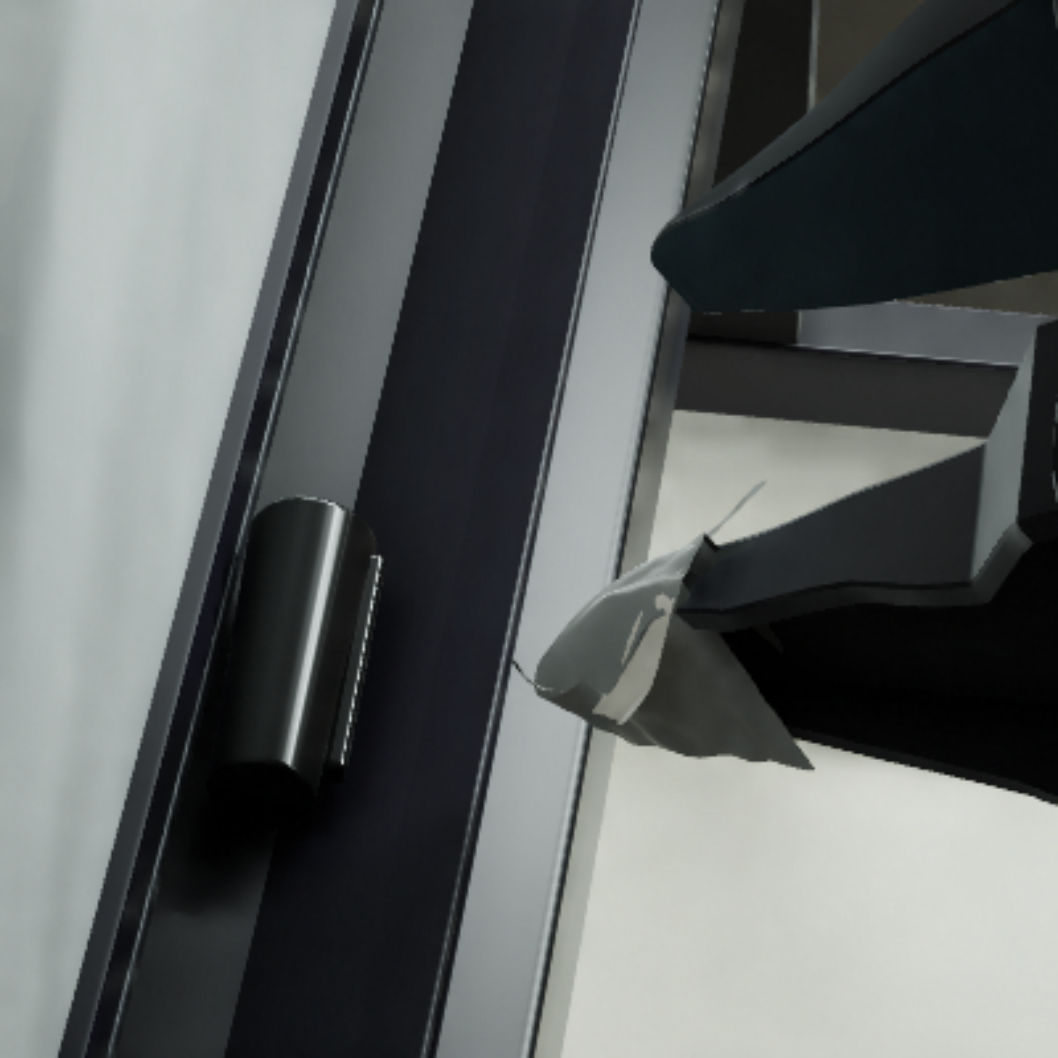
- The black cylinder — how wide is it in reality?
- That'd be about 0.6 inches.
